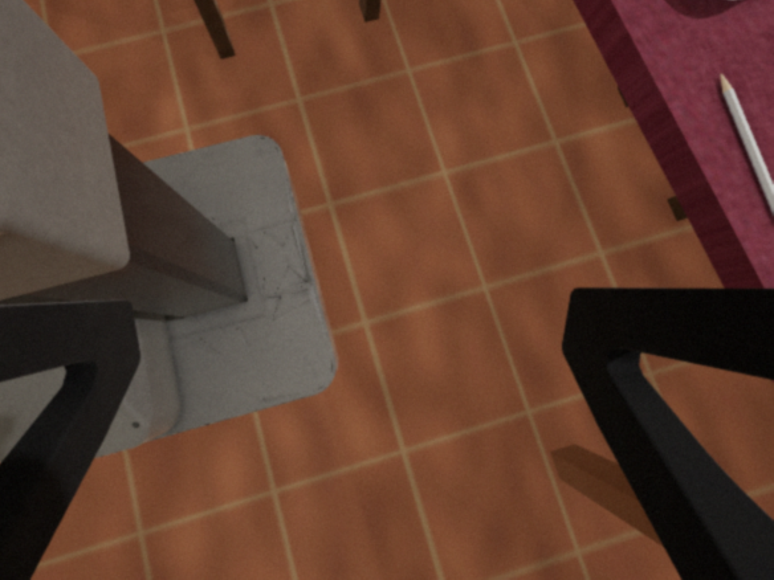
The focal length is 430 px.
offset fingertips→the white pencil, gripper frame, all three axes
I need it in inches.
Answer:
11.1 to the right, then 1.6 up, then 9.6 forward
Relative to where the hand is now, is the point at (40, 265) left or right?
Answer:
left
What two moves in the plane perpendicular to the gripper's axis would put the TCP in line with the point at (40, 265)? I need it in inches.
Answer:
7.5 to the left, then 1.7 down
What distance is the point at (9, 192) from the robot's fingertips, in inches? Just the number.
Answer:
8.2
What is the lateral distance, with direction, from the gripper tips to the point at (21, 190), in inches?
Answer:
6.5 to the left
